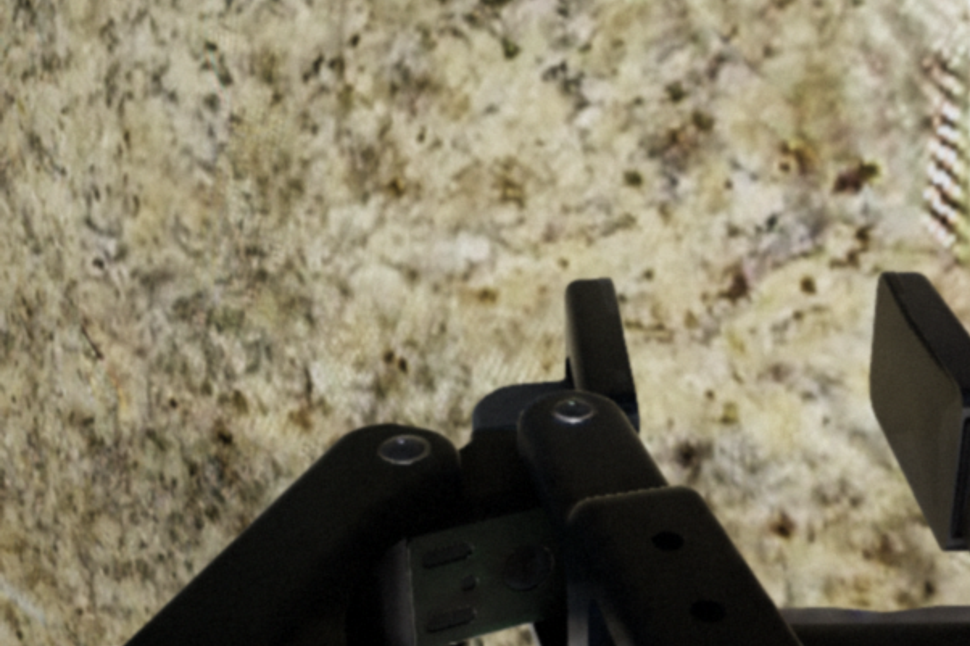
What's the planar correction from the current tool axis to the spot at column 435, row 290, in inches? Move 2.2 inches to the left and 2.2 inches down.
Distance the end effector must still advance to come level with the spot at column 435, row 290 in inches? 5.7 inches more.
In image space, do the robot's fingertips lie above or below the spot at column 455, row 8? The robot's fingertips appear below the spot at column 455, row 8 in the frame.
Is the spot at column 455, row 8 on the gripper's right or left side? Easy: left.
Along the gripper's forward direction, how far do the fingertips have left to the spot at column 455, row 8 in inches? Around 6.3 inches to go.
